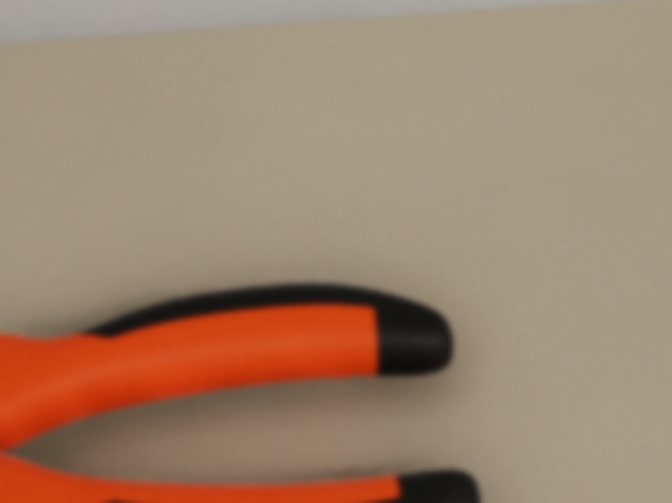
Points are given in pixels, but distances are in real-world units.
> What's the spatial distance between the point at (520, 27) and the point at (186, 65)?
Straight line: 3.0 inches.
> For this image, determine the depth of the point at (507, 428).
Roughly 14.9 inches from the viewpoint.
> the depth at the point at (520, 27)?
18.0 inches, roughly.
